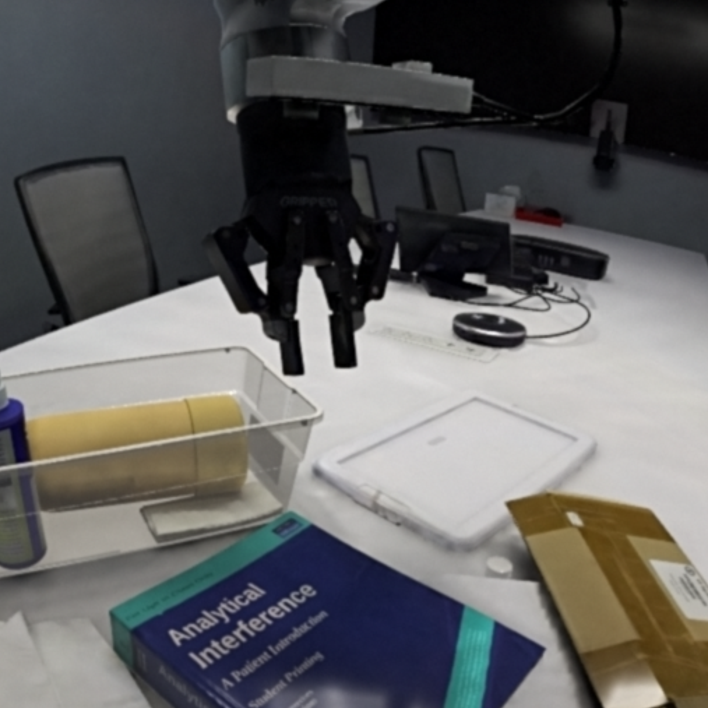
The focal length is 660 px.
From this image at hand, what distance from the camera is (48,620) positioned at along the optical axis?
1.437 feet

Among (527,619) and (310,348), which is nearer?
(527,619)

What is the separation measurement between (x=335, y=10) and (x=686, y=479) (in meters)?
0.669

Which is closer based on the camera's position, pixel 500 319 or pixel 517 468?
pixel 517 468

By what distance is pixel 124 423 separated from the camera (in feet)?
1.856

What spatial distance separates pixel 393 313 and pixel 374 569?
865 millimetres

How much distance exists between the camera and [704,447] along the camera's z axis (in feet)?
2.802

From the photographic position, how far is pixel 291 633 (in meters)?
0.405

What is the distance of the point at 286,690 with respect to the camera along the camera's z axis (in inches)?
14.10

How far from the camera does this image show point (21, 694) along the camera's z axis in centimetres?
32.7

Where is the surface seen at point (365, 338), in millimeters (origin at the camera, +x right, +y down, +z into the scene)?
(19, -26, 1141)

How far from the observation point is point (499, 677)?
37.9 centimetres

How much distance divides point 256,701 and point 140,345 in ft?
2.538

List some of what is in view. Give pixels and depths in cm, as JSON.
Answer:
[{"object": "blue book", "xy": [293, 633], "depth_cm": 40.6}, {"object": "brown cardboard box", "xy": [651, 596], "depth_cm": 44.3}, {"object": "white plastic storage box lid", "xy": [458, 460], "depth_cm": 73.4}]

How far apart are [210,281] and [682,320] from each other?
1171 mm

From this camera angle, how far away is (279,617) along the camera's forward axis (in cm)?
41.9

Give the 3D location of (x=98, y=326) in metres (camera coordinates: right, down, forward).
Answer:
(-0.449, -0.058, 1.117)
